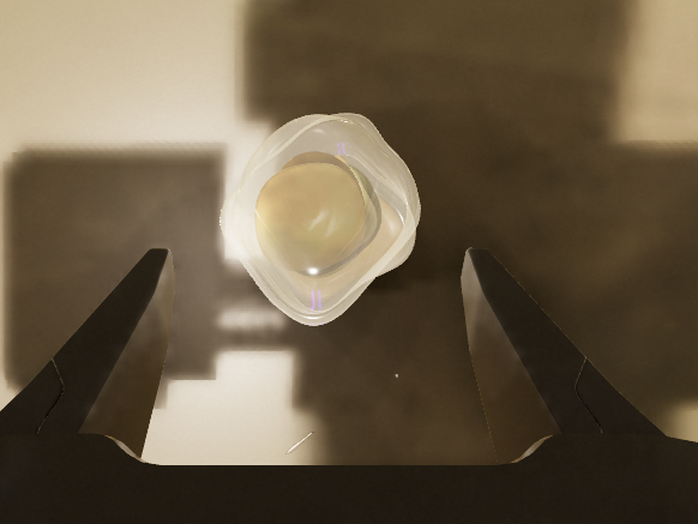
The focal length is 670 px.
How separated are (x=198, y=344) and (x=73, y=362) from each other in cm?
7.1

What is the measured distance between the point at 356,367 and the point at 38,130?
103 millimetres

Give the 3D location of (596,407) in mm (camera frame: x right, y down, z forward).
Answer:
(37, 21, 107)

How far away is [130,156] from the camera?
167mm

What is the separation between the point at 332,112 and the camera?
167 millimetres

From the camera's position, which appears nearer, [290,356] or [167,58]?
[167,58]

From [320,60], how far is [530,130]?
0.056m

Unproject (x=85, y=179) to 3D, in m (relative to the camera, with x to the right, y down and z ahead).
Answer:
(-0.068, -0.022, 0.167)

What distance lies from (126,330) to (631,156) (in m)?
0.131

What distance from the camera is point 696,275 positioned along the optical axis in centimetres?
18.4

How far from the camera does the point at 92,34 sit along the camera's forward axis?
0.518 feet

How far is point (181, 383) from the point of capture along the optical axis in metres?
0.184

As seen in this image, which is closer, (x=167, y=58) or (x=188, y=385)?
(x=167, y=58)

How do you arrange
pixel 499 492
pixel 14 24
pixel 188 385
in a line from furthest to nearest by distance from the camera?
pixel 188 385 → pixel 14 24 → pixel 499 492

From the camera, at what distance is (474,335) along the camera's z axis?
0.138 m

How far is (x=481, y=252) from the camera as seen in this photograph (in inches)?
5.47

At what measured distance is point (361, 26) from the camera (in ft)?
0.529

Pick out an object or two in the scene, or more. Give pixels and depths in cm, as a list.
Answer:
- clear plastic food container [342,208]: 14.4 cm
